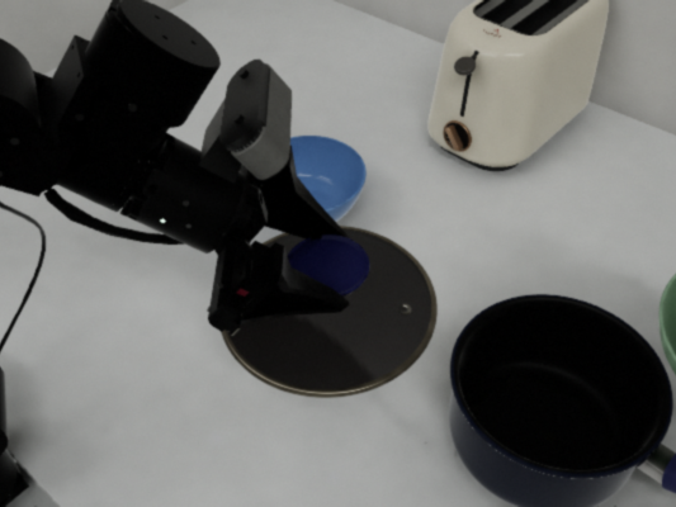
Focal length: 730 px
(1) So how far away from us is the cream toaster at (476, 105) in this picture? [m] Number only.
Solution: 0.79
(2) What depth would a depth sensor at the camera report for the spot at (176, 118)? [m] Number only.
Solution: 0.41
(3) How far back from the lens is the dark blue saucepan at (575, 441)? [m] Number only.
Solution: 0.61
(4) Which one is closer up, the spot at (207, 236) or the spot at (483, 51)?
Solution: spot at (207, 236)
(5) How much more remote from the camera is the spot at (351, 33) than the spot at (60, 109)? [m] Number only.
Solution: 0.68
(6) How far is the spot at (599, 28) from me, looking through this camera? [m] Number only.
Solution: 0.82
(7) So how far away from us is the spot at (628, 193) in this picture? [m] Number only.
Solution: 0.82
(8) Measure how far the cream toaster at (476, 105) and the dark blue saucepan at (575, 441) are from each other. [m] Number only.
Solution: 0.36
